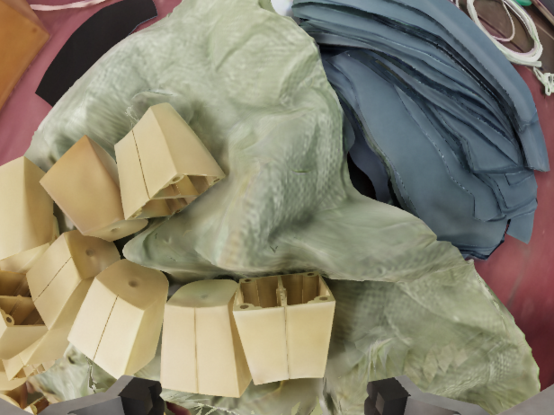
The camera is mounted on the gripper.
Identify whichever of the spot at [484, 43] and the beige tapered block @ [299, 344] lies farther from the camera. the spot at [484, 43]
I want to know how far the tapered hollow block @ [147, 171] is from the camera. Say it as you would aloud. seven inches
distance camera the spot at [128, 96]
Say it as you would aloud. seven inches
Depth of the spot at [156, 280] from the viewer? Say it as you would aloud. eight inches
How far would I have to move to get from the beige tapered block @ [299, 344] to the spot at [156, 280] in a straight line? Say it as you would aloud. four inches
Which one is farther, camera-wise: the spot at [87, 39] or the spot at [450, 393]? the spot at [87, 39]
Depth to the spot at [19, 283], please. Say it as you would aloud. seven inches
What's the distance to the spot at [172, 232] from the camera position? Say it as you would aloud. eight inches
